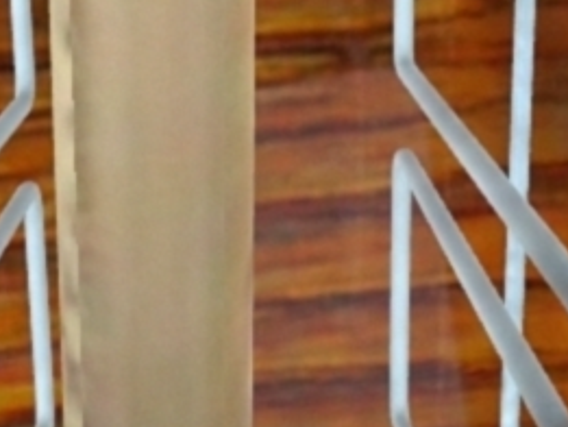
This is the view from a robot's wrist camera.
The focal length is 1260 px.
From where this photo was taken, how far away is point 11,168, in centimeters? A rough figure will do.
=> about 31 centimeters
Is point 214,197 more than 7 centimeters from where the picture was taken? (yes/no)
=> yes
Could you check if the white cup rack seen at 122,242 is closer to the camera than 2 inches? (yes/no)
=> no
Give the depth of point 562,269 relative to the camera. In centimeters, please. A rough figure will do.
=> about 14 centimeters
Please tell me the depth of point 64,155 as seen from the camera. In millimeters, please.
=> about 87 millimeters
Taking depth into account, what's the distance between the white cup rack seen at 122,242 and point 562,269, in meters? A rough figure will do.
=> about 0.07 meters
